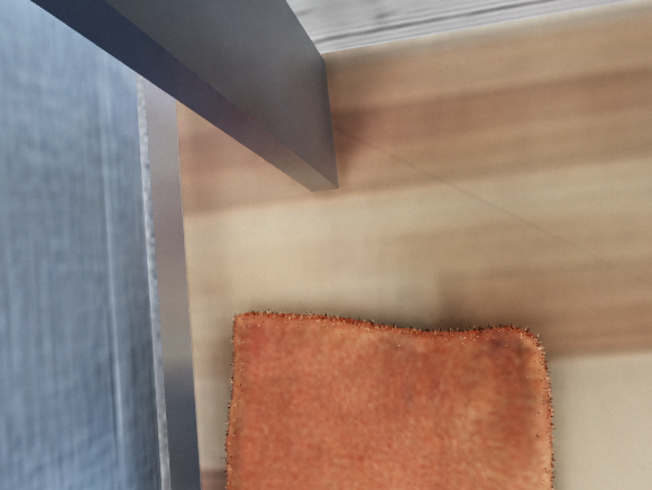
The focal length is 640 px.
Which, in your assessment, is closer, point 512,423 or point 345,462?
point 512,423

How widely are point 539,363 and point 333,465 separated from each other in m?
0.074

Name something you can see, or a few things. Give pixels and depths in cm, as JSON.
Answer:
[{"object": "folded orange towel", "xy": [424, 442], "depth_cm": 20.0}]

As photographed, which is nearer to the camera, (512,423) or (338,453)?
(512,423)

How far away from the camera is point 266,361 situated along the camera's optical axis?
21.5cm

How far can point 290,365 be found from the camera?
0.214m

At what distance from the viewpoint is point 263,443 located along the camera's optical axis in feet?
0.700

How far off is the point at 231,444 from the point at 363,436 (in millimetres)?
45

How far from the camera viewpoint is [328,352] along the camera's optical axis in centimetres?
21.1

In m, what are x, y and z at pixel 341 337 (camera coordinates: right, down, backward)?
(0.005, 0.030, -0.210)

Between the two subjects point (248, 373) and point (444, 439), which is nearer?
point (444, 439)

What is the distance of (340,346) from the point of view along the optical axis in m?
0.210

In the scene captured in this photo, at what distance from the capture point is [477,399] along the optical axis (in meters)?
0.186

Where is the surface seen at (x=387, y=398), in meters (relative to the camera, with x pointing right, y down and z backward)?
(0.020, 0.049, -0.204)

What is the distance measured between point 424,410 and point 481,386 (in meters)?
0.021

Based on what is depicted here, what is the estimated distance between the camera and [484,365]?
0.188 metres

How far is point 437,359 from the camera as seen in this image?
19.6 cm

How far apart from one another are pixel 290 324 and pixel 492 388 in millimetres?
68
